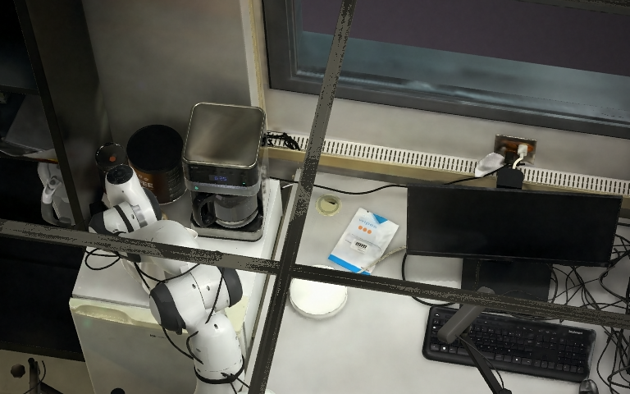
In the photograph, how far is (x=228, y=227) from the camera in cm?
466.9

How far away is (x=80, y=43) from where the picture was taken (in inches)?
173.86

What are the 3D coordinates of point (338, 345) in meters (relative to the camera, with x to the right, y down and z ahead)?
(0.064, 0.410, 4.661)

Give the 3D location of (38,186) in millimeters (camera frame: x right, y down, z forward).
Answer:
(-812, -30, 4968)

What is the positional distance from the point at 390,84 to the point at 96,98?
0.808 meters

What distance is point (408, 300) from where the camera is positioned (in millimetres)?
4736

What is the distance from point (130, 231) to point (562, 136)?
1.267m

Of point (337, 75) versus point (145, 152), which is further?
point (145, 152)

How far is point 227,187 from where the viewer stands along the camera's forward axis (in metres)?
4.483

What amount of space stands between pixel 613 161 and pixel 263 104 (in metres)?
0.990

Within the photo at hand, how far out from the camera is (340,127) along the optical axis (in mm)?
4828

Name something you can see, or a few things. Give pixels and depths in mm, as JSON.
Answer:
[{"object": "water filter pitcher", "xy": [64, 215], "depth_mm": 4840}]

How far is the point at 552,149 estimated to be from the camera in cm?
471.8

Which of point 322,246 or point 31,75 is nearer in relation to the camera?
point 31,75

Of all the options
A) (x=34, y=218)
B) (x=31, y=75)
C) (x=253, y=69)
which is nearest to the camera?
(x=31, y=75)

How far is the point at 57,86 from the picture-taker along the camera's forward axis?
425.3 cm

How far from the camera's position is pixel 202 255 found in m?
2.595

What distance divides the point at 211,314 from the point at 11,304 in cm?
184.0
